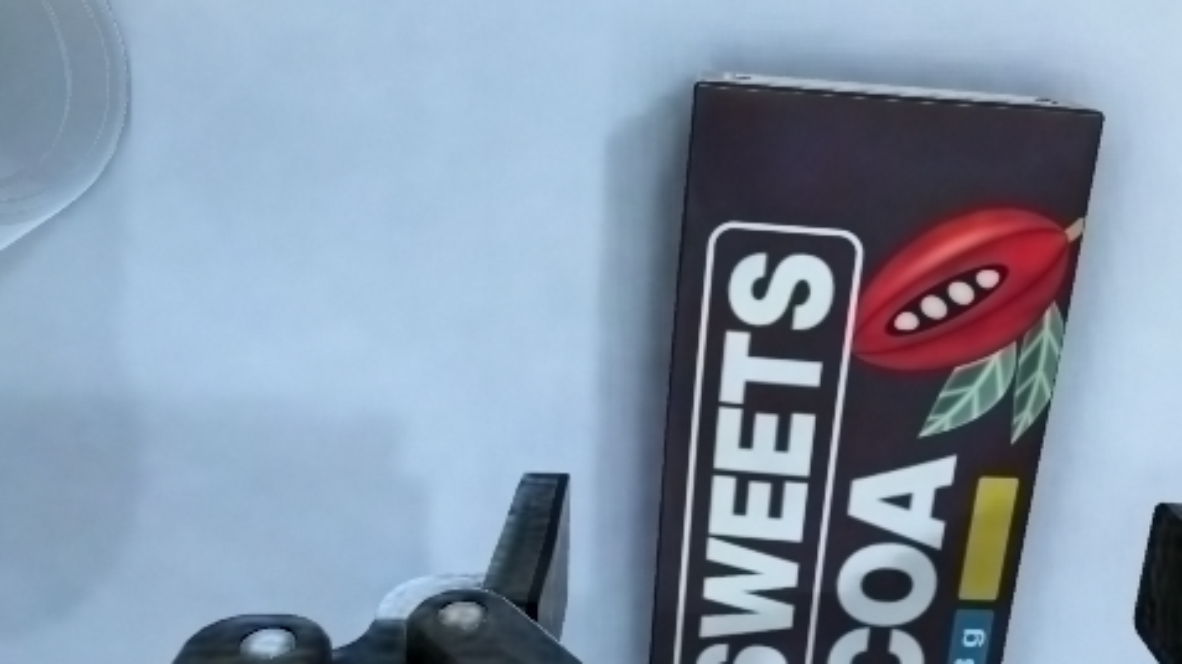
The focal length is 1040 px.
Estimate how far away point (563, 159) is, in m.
0.18
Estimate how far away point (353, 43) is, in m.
0.18
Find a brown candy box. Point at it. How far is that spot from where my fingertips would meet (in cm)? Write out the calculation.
Where the fingertips would meet: at (844, 505), depth ~ 16.8 cm
Brown candy box: at (918, 454), depth ~ 17.5 cm
Forward = object depth - fingertip depth = 17.5 - 16.8 = 0.7 cm
Right of the fingertips ~ 1.4 cm
Down from the fingertips ~ -0.7 cm
Total distance = sqrt(forward**2 + right**2 + down**2) = sqrt(0.7**2 + 1.4**2 + (-0.7)**2) = 1.7 cm
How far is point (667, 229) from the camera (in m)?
0.19
